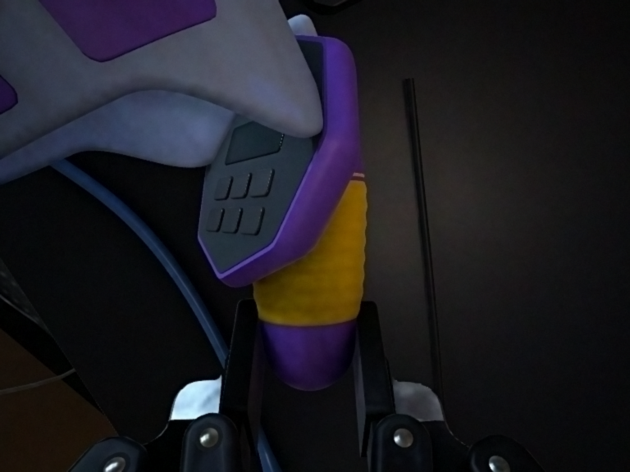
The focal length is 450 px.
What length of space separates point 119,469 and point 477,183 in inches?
6.68

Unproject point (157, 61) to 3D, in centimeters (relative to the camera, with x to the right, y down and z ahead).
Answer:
(-2.3, -2.6, 6.8)

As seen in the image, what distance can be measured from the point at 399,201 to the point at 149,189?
0.347ft

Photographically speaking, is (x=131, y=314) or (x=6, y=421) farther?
(x=6, y=421)

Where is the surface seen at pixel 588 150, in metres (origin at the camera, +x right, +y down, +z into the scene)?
(0.121, -0.038, 0.200)

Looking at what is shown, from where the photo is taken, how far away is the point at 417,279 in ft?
0.671

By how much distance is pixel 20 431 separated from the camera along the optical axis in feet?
2.213

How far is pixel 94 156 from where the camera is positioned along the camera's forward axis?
185 millimetres

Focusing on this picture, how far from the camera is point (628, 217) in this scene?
0.680ft

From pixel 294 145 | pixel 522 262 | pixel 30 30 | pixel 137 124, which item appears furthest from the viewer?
pixel 522 262

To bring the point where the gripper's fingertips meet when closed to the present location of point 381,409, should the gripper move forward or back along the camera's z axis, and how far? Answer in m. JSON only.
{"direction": "back", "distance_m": 0.035}

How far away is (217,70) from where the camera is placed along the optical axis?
2.87 inches

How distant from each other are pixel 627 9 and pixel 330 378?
0.196 m

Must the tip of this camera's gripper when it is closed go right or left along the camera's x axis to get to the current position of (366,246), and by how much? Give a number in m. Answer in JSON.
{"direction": "right", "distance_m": 0.024}

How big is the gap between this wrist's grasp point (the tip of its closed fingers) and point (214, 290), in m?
0.072

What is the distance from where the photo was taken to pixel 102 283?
0.637ft

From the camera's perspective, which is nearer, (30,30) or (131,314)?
(30,30)

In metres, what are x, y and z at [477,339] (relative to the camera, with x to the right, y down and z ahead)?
(0.076, 0.049, 0.212)

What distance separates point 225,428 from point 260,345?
0.034 metres

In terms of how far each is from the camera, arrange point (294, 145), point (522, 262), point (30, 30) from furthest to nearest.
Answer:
1. point (522, 262)
2. point (294, 145)
3. point (30, 30)

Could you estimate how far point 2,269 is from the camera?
2.791 feet

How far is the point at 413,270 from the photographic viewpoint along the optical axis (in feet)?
0.668

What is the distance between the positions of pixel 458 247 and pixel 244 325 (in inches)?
4.61

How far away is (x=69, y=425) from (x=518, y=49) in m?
0.846

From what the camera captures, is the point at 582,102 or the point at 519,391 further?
the point at 519,391

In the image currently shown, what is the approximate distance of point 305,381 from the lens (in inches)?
4.88

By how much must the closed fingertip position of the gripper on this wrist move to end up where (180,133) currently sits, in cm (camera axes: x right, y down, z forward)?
(-4.1, -5.9, 0.3)
